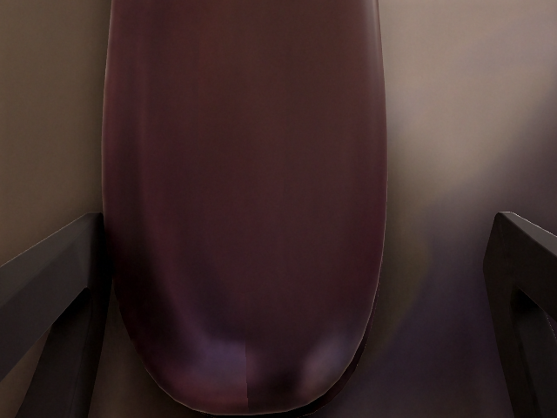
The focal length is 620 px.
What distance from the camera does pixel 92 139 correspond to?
145 mm

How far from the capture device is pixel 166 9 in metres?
0.119

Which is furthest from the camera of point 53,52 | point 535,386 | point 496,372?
point 53,52

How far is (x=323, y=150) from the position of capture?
113mm

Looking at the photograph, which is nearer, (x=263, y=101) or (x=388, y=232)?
(x=263, y=101)

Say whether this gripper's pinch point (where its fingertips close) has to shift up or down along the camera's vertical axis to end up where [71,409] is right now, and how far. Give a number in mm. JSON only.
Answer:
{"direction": "down", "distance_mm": 27}

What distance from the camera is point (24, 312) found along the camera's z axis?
83mm

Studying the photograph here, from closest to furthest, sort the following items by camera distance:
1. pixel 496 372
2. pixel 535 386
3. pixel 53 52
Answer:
1. pixel 535 386
2. pixel 496 372
3. pixel 53 52

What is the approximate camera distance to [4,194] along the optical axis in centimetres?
14.2

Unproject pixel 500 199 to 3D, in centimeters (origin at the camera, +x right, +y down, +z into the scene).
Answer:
(5.1, -0.2, 14.1)

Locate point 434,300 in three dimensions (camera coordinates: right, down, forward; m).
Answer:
(0.034, 0.020, 0.135)

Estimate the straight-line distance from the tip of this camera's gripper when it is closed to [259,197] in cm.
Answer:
1.5

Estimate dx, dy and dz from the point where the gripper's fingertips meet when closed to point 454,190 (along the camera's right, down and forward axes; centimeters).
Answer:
(3.6, -1.0, 2.2)

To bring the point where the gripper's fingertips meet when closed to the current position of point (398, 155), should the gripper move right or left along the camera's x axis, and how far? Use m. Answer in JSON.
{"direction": "right", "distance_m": 0.024}

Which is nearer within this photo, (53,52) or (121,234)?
(121,234)

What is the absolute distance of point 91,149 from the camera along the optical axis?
14.5cm

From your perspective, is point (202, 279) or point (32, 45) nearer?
point (202, 279)

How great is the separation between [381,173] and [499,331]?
3.6cm

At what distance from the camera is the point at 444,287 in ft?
0.446

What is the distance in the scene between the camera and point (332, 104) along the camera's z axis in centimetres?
11.6

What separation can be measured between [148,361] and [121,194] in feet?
0.096

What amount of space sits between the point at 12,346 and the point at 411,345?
0.271ft

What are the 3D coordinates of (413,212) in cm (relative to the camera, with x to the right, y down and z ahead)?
(3.1, 0.1, 14.1)

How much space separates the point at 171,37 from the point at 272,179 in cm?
3.4

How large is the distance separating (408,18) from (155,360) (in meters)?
0.103

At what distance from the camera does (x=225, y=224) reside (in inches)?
4.25

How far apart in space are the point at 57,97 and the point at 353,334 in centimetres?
9.1
